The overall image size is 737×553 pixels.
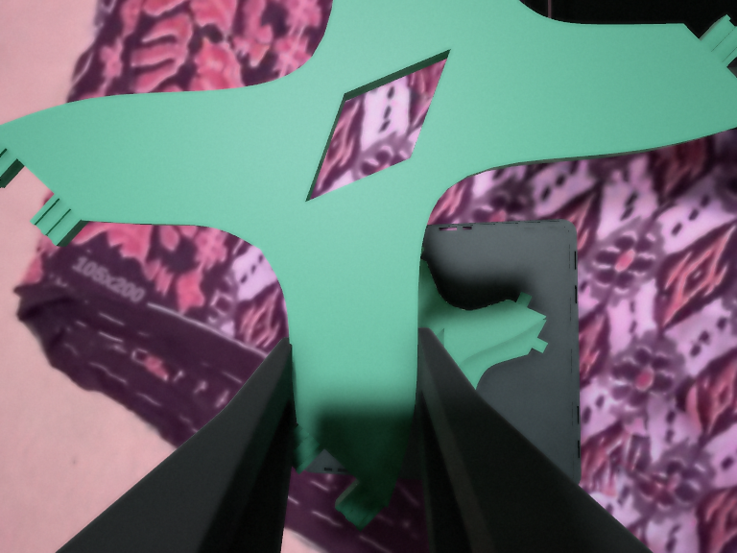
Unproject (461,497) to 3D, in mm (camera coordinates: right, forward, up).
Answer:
(14, 74, -32)

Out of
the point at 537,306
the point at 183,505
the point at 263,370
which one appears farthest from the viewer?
the point at 537,306

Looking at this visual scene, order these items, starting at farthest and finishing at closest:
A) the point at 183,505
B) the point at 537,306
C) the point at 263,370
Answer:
the point at 537,306 > the point at 263,370 > the point at 183,505

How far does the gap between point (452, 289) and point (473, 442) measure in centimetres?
32.4

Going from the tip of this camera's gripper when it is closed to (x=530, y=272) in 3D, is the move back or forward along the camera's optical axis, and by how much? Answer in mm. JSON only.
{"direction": "forward", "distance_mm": 257}

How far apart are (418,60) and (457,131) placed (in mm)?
18

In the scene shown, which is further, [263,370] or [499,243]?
[499,243]

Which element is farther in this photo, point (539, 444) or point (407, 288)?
point (539, 444)

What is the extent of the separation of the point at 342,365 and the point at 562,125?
7.5 centimetres

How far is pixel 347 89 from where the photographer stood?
0.114m

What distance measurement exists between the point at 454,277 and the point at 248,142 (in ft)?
0.977

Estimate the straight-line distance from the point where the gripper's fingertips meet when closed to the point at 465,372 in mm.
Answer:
281

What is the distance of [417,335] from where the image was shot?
118 millimetres

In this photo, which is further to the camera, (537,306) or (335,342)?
(537,306)

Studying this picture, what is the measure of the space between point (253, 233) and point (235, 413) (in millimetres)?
44

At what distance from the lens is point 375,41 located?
0.374 feet

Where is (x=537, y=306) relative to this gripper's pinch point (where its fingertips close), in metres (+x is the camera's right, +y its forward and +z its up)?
(0.132, 0.257, -0.005)

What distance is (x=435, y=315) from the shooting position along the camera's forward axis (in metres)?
0.387

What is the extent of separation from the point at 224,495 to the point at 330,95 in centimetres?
8.5

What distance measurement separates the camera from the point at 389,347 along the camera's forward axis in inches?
4.61

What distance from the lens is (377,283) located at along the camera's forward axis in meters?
0.116

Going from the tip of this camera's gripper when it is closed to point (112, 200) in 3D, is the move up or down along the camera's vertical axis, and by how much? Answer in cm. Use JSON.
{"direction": "up", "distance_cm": 3.6}

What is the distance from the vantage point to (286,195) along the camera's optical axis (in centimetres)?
11.5

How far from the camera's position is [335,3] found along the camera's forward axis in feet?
0.372

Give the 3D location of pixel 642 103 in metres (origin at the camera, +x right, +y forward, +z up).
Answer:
(0.062, 0.115, 0.039)

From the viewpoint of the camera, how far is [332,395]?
0.117 meters

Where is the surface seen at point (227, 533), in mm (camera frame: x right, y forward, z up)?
(-20, 71, -36)
